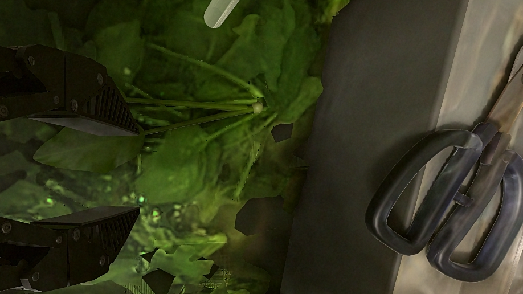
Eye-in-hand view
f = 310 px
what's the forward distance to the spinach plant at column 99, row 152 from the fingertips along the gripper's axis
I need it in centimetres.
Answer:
3.5 centimetres
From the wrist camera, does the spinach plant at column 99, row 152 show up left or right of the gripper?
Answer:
left
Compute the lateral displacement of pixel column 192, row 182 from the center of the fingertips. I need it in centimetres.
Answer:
right: 3.3 centimetres
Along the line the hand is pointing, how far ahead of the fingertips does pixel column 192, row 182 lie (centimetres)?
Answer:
7.0 centimetres
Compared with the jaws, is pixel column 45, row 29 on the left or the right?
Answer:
left
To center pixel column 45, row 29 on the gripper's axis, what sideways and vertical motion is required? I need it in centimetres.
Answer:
left: 6.2 centimetres, up: 10.1 centimetres
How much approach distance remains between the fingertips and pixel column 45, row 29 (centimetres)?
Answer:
1.7 centimetres
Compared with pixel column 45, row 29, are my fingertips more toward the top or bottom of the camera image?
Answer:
bottom
